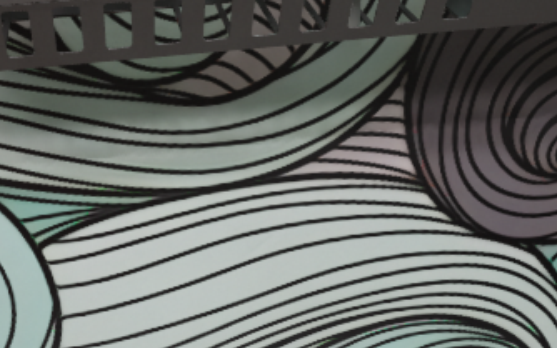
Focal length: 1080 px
Where along the depth axis is the surface at (529, 130), counting from the camera, in metres? roughly 0.494 m
From where this photo was taken, how far away is the surface at (494, 202), in metres? roughly 0.506 m
How far is the surface at (356, 263) from me, looking through this camera, in metres? roughly 0.508 m
Given 0.7 m, is the surface at (482, 119) nearer the camera than that? (Y/N) Y
